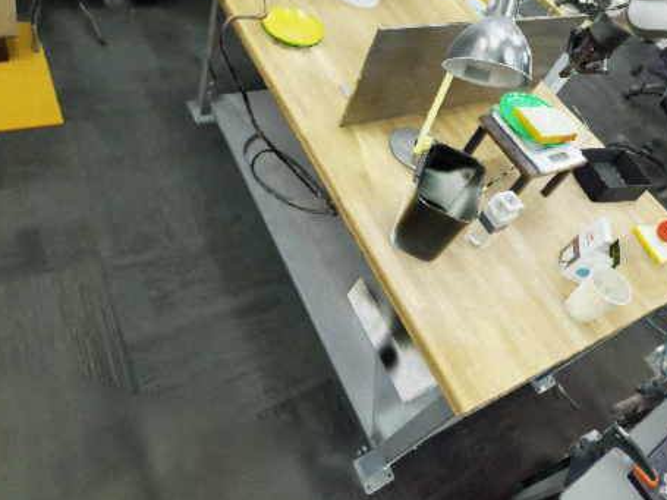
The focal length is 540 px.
- camera to the black trash bin @ [433, 188] distance pls
(in cm) Number only.
= 119.3
- Tell me which of the white cup @ [607, 295] and the black open box @ [626, 176] is more distant from the lens.
= black open box
- Between the spot at pixel [94, 131] and the bread slice @ [540, 120], what's closest to the camera?
= bread slice @ [540, 120]
